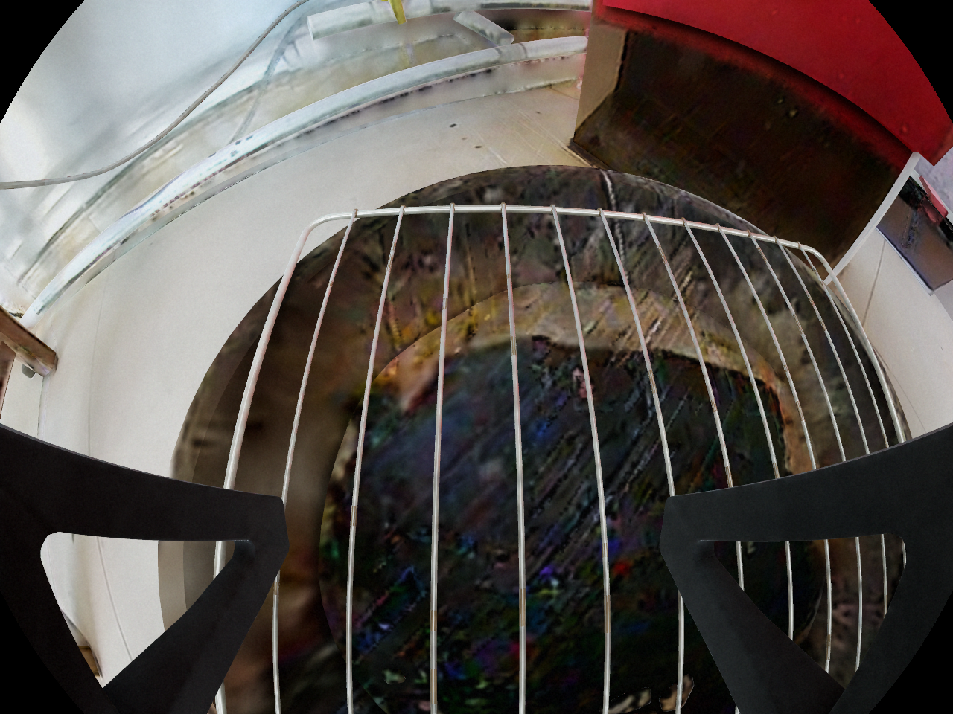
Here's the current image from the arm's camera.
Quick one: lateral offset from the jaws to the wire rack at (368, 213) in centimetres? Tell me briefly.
5 centimetres to the left, approximately.
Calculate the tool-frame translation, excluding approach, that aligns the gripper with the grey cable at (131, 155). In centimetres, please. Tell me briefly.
Approximately 35 centimetres to the left and 25 centimetres up.
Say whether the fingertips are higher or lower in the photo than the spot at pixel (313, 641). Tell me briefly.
The fingertips are higher in the photo.
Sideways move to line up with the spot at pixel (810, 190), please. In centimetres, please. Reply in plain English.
26 centimetres to the right to line up with the spot at pixel (810, 190).
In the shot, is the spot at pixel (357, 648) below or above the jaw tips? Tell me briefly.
The spot at pixel (357, 648) appears below the jaw tips in the shot.
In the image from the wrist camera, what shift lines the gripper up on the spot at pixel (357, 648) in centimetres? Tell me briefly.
Just 5 centimetres to the left and 9 centimetres down.
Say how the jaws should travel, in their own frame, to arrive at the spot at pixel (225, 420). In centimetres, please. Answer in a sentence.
Shift 10 centimetres to the left, 2 centimetres up and 5 centimetres forward.
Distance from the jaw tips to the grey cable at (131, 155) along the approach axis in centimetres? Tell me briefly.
Around 13 centimetres to go.
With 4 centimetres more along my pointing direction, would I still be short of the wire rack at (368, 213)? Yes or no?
Yes.
